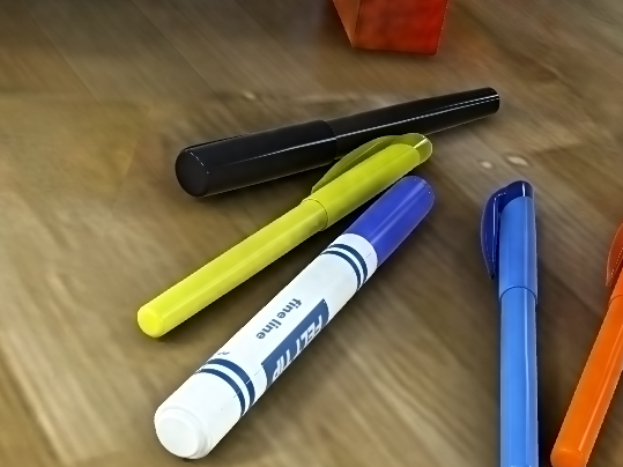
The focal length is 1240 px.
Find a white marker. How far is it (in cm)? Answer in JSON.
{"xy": [220, 384], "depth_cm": 28.0}
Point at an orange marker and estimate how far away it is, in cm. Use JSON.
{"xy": [570, 440], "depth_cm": 29.4}
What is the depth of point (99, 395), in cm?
29.2
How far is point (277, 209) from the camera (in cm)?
37.4
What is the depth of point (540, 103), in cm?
47.0
